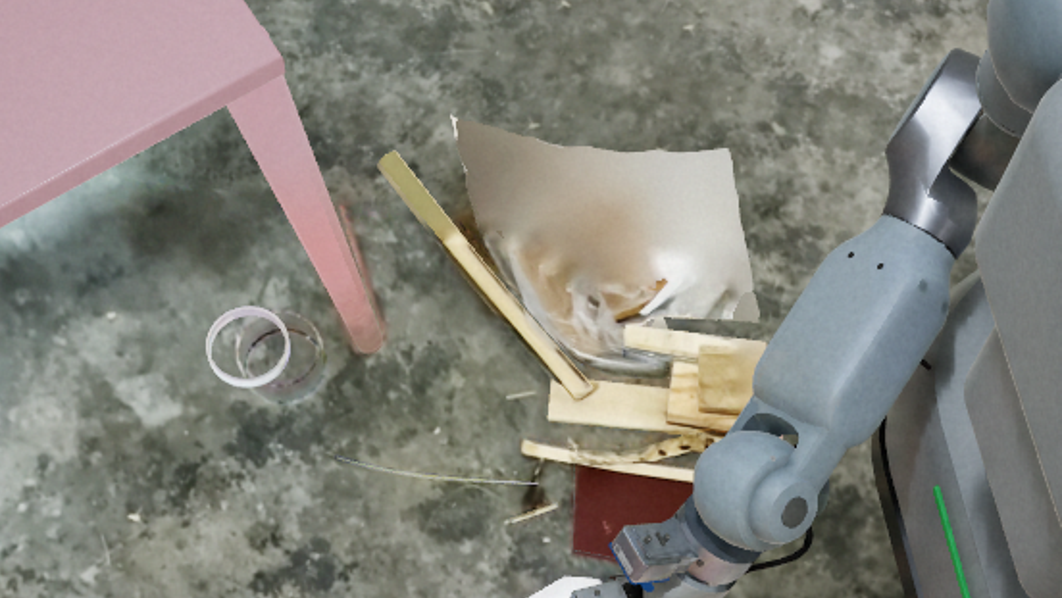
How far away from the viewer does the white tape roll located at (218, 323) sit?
Around 1.92 metres
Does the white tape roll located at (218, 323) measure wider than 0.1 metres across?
Nope
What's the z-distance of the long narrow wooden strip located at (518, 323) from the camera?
Around 1.90 metres
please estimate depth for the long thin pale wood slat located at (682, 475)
Around 1.85 metres
